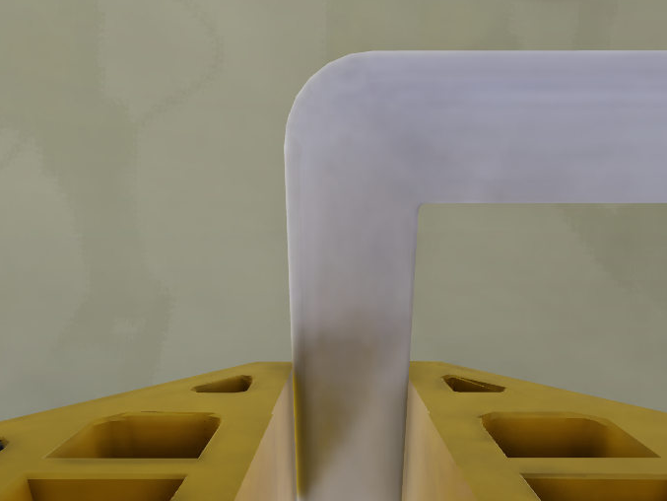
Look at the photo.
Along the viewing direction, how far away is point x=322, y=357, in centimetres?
about 6.7 centimetres

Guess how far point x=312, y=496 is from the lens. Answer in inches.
about 3.0 inches

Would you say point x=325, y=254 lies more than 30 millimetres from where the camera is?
yes

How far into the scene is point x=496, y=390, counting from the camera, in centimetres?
about 6.5 centimetres

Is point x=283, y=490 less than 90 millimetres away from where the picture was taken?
yes

